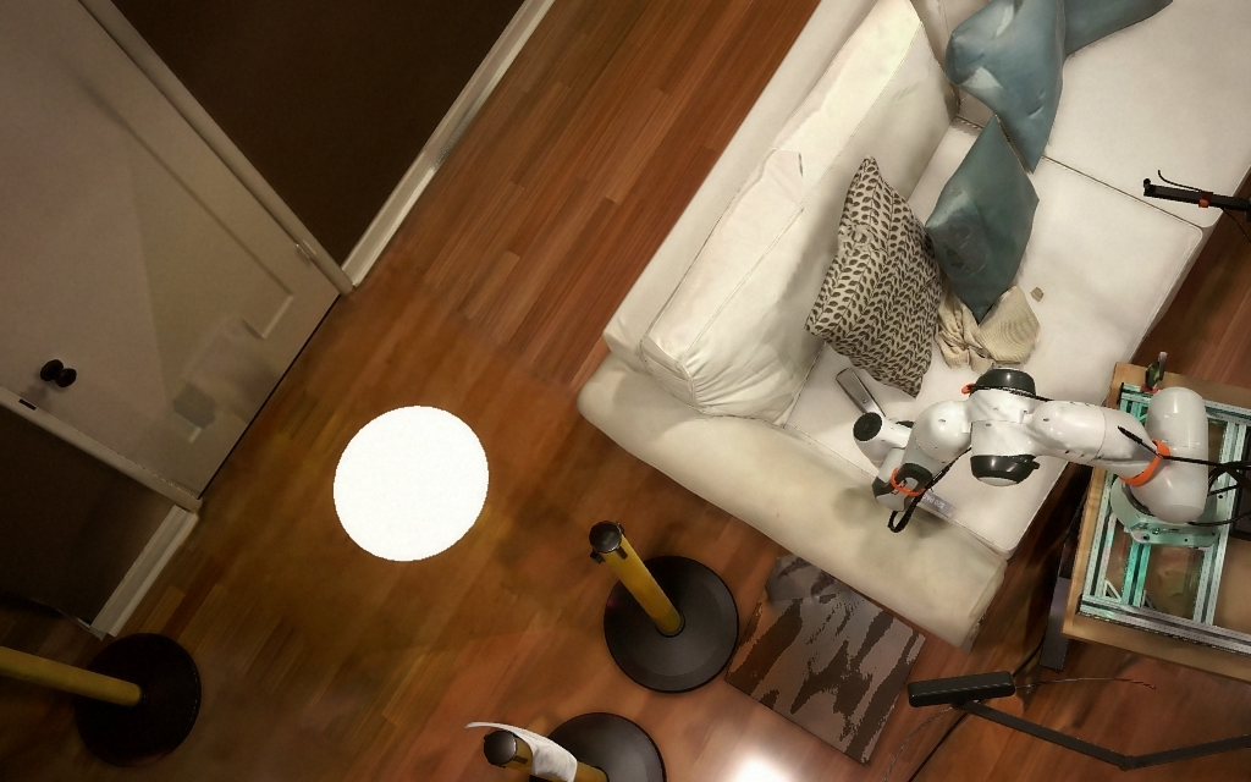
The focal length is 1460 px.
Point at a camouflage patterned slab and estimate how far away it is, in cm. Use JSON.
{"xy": [806, 631], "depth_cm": 378.0}
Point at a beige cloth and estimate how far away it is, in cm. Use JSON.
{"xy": [1002, 323], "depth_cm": 344.4}
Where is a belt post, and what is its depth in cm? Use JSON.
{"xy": [613, 744], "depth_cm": 376.3}
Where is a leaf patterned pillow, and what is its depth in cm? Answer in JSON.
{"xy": [891, 262], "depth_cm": 323.2}
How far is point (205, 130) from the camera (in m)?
3.413
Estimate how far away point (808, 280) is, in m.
3.398
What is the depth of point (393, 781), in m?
3.860
